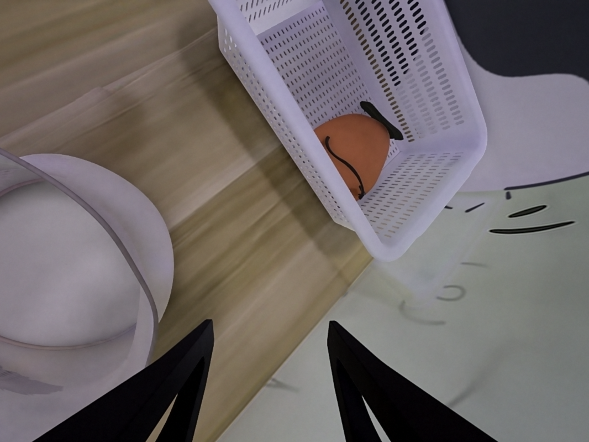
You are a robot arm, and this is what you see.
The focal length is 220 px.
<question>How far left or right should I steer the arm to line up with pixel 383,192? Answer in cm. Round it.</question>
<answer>Maybe 17 cm right.</answer>
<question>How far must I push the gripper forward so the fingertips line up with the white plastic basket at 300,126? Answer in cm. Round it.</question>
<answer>13 cm forward.</answer>
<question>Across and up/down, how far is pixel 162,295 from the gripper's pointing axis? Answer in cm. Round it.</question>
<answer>The gripper should go 10 cm left and 5 cm down.</answer>
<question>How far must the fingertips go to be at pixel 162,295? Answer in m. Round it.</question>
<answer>It measures 0.14 m.</answer>
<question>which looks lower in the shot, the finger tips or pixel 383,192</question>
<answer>In the shot, the finger tips appear lower than pixel 383,192.</answer>
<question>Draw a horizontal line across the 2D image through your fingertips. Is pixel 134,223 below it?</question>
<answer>Nope.</answer>
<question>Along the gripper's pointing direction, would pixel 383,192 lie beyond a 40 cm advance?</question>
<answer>nope</answer>
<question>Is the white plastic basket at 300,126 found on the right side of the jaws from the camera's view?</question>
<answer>yep</answer>
